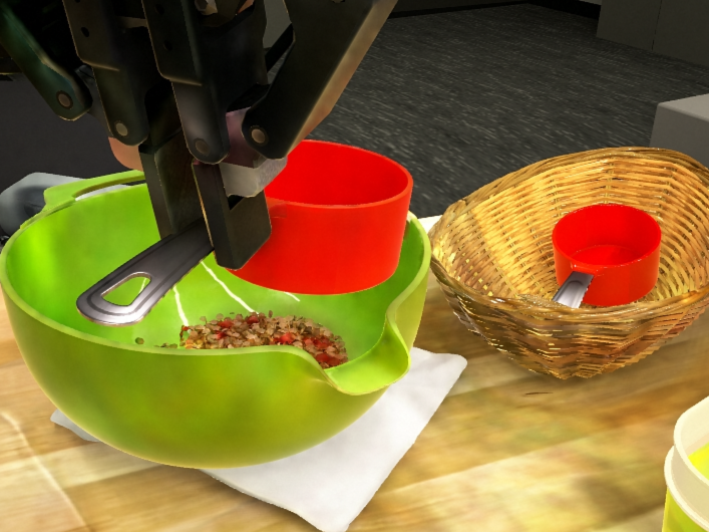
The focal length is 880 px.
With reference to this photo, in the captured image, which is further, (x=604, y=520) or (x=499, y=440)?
(x=499, y=440)

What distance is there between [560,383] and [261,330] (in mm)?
159

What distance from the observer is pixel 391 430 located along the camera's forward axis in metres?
0.421

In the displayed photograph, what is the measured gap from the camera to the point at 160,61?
21.2 centimetres

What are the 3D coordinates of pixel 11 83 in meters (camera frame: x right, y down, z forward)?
(-0.611, -0.324, 1.560)

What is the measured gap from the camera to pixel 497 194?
1.814 ft

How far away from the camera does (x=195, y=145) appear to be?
0.230m

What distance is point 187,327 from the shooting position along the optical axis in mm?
467

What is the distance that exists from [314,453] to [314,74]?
240 millimetres

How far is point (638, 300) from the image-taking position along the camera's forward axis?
0.535 meters

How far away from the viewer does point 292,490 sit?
1.236 ft

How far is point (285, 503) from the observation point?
0.368 meters

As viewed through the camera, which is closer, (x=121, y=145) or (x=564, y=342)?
(x=121, y=145)

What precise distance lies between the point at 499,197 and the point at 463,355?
0.119m

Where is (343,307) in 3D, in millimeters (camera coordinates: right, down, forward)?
(-6, 22, 464)

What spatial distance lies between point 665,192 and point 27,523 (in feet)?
1.380

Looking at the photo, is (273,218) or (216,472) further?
(216,472)
